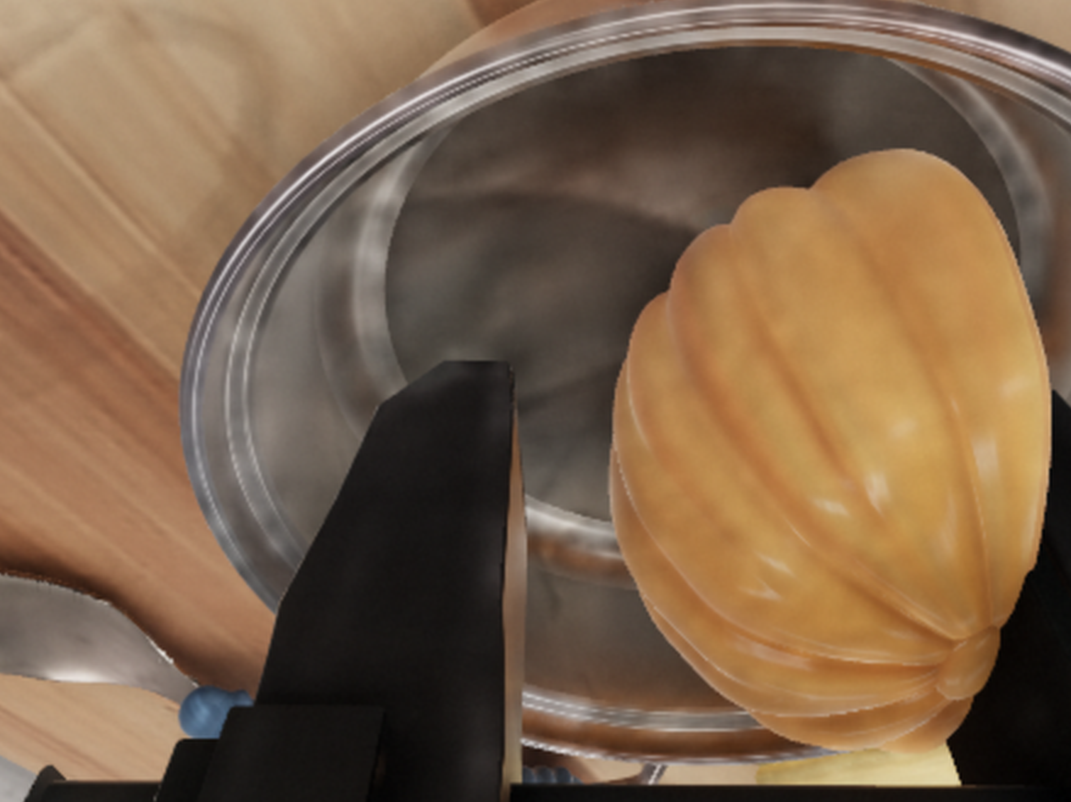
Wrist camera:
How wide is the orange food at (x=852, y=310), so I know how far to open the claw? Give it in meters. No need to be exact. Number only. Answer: 0.04
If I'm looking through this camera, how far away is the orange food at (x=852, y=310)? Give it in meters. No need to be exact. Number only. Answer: 0.07
